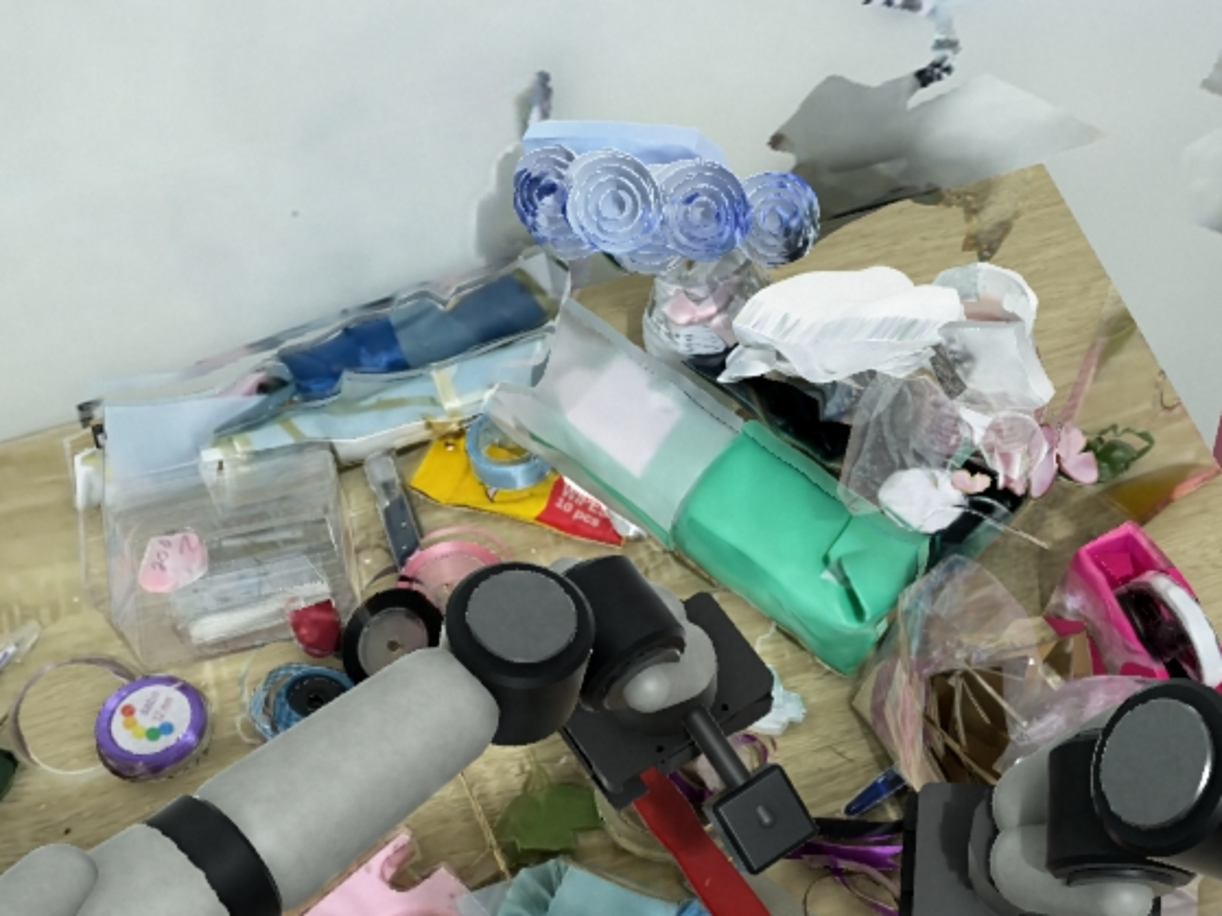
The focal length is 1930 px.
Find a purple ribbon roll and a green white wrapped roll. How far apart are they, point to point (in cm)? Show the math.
Purple ribbon roll: at (162, 735), depth ≈ 119.1 cm
Green white wrapped roll: at (702, 492), depth ≈ 118.8 cm
Offset in the image plane ≈ 36.6 cm
Depth offset = 119.1 − 118.8 = 0.3 cm
Distance = √(offset in the image plane² + depth offset²) = √(36.6² + 0.3²) = 36.6 cm
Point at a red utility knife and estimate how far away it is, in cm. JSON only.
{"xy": [744, 910], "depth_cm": 110.3}
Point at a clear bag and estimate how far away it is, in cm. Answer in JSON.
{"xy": [993, 628], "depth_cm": 108.9}
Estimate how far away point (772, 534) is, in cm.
117.0
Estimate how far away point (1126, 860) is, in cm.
70.8
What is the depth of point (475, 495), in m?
1.299
